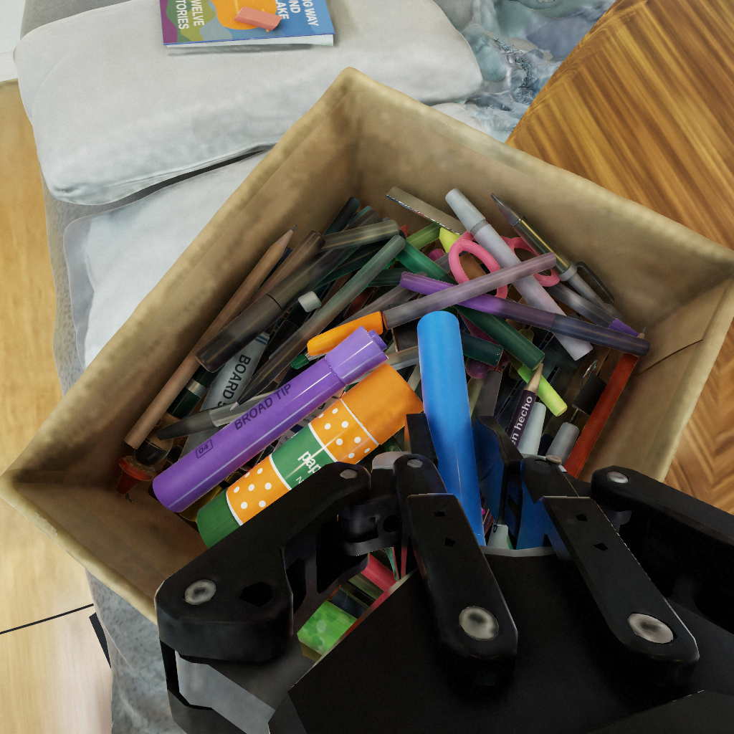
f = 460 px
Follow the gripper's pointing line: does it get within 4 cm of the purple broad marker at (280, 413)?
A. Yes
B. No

B.

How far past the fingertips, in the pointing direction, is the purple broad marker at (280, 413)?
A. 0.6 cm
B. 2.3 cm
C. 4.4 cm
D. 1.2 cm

B.

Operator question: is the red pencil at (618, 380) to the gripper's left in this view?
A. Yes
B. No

B.

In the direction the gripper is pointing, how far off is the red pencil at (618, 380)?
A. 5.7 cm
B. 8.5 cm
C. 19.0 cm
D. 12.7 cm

A.

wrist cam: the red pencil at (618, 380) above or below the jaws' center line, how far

0.6 cm up

